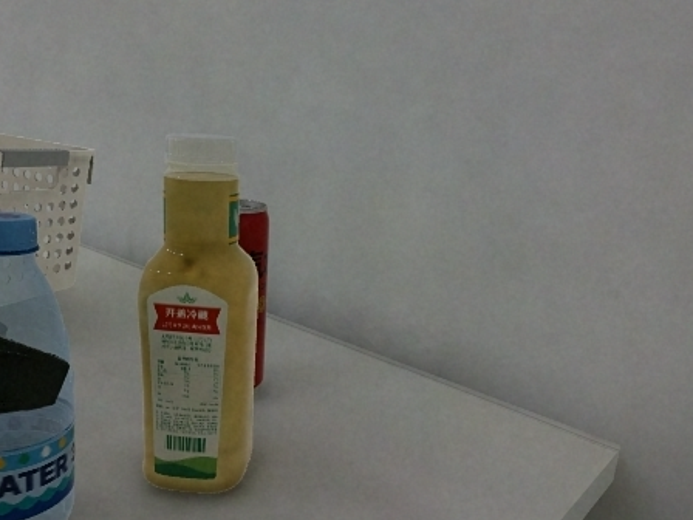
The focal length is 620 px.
Relative to the camera, the yellow bottle at (204, 378) sits at a depth of 33.7 cm.
The 3D distance between point (370, 302) and point (461, 271) comes to 10.1 cm.
Measured from the camera, the farther of point (429, 243) and point (223, 231) is point (429, 243).
Between point (200, 361) and point (461, 271), the one that comes first in depth is point (200, 361).
Looking through the camera, point (42, 458) is about 28.1 cm away.
The z-distance from the camera to point (574, 314) is 45.0 cm.
Point (370, 302) has a depth from the camera of 56.9 cm.
